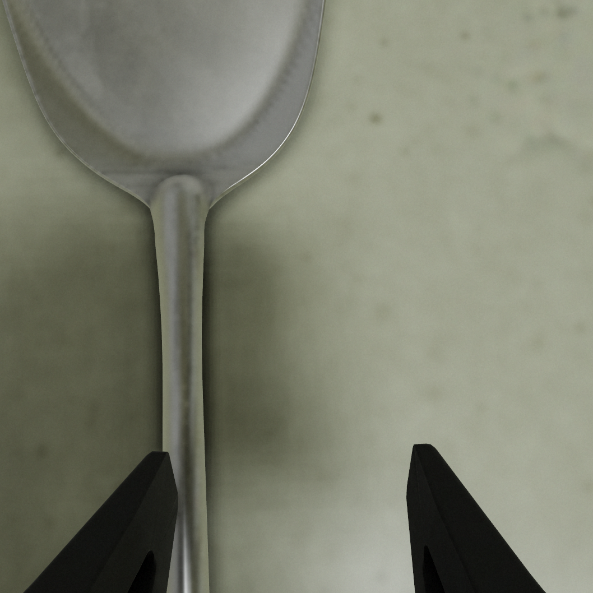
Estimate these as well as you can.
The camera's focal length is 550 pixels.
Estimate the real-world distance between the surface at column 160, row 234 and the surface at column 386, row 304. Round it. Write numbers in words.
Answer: seven centimetres
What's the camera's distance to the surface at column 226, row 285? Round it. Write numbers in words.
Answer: seventeen centimetres
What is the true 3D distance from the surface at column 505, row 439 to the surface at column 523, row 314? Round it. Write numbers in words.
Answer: four centimetres
